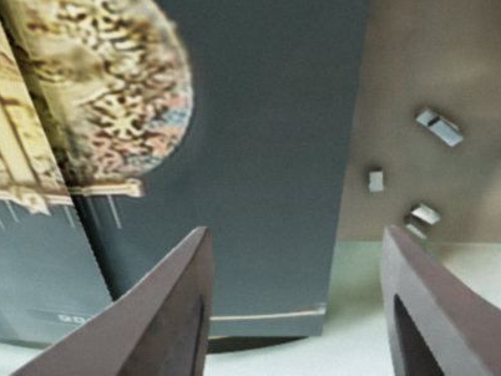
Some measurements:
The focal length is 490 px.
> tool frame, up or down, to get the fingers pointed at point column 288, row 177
Down
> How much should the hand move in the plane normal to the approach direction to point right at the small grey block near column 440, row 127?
Right 0.096 m / down 0.073 m
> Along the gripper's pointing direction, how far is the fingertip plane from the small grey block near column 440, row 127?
Around 0.192 m
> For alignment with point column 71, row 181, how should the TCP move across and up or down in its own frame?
Left 0.099 m / down 0.049 m
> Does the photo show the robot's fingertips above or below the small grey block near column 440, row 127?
Below
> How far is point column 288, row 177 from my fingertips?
Around 0.112 m
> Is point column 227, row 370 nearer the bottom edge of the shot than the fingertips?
Yes
